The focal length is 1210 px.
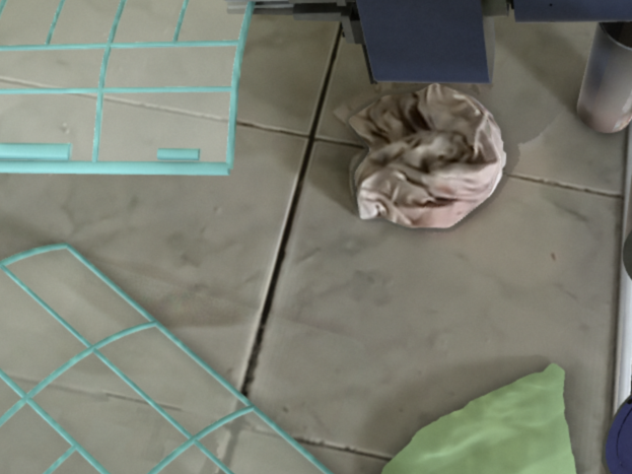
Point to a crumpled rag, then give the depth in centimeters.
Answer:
(443,131), 95.6 centimeters

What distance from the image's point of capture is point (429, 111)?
3.215 feet

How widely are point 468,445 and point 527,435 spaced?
42 millimetres

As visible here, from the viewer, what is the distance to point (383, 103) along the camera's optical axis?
1006 mm

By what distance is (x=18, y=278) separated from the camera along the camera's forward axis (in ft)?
2.834

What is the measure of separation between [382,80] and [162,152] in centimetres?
16.8

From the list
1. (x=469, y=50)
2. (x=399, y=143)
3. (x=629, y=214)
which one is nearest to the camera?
(x=629, y=214)

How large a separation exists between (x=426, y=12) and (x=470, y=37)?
35 millimetres

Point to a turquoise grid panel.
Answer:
[83, 15]

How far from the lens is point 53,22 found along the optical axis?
87.0 cm

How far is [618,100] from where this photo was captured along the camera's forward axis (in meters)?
0.966

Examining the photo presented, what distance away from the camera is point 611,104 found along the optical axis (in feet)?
3.187

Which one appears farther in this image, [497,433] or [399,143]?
[399,143]

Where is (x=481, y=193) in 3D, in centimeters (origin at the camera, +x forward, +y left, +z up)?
(94.5, -12.9, 3.4)

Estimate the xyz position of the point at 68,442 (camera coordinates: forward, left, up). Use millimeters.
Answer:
(788, 161, -134)

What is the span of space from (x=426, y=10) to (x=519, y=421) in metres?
0.290

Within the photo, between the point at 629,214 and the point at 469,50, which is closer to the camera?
the point at 629,214

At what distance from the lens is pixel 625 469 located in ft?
1.781

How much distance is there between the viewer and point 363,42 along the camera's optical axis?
2.744 ft
